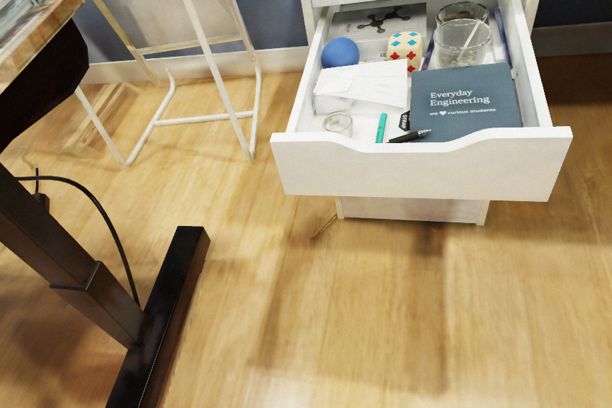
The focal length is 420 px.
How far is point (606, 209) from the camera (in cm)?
100.7
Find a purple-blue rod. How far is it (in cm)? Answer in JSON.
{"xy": [503, 43], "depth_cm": 67.1}
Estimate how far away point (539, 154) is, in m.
0.45
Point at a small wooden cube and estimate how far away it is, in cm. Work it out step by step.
Location: (397, 47)
Edge pixels: (386, 53), (421, 53)
Apparent span = 421 - 386 = 35 px
Real span ~ 5.4 cm
Distance from the camera = focal length * real span / apparent span = 420 * 5.4 / 35 = 64.8 cm
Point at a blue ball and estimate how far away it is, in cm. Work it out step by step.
Location: (339, 46)
Edge pixels: (320, 54), (359, 49)
Apparent span = sqrt((359 - 320)**2 + (54 - 49)**2) = 39 px
Real span ~ 6.3 cm
Distance from the camera = focal length * real span / apparent span = 420 * 6.3 / 39 = 67.8 cm
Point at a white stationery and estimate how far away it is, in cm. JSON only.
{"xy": [386, 76], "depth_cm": 66.3}
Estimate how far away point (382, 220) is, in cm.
113.4
